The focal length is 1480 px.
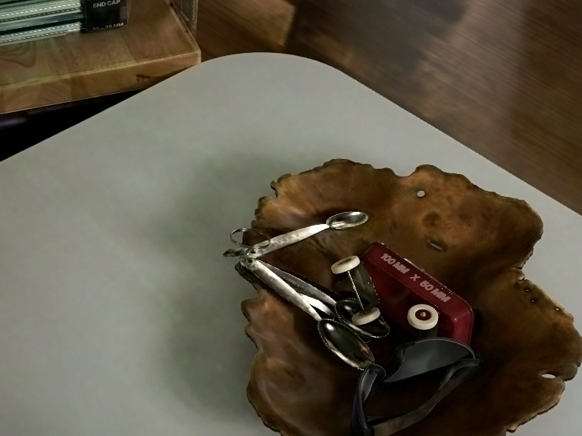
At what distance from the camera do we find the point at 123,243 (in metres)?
1.180

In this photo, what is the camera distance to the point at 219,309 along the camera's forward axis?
1.123m

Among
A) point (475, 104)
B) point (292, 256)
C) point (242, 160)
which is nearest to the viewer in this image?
point (292, 256)

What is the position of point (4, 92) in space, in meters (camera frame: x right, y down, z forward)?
(-0.257, -0.112, 1.322)

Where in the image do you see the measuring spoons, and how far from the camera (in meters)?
(341,333), 1.073 meters

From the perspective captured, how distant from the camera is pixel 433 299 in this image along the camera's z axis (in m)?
1.043

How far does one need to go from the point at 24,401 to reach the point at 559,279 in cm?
42.2

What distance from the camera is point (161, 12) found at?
141.9 centimetres

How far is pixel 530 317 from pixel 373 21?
1792mm

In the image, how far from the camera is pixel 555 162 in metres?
2.472

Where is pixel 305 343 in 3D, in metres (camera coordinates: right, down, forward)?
(0.010, 0.091, 1.072)

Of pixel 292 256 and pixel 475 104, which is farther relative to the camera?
pixel 475 104

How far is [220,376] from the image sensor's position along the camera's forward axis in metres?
1.070

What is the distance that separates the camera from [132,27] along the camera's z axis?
1397mm

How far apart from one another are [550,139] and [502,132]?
0.082m

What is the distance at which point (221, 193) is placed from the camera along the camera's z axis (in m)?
1.230

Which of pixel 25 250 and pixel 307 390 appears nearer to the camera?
pixel 307 390

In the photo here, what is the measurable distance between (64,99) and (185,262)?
0.871 ft
